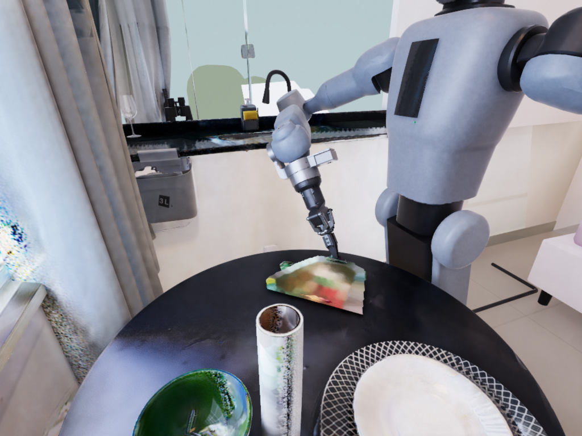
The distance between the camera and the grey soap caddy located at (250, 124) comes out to 175.8 centimetres.
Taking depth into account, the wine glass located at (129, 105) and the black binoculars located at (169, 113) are 25.3 centimetres apart.
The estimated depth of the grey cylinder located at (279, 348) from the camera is 29.0 centimetres.
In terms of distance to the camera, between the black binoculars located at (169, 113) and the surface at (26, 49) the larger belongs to the black binoculars located at (169, 113).
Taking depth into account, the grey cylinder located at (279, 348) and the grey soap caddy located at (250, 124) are 163.4 centimetres apart.
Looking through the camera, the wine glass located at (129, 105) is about 153.2 centimetres away.
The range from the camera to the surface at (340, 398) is 40.9 centimetres.
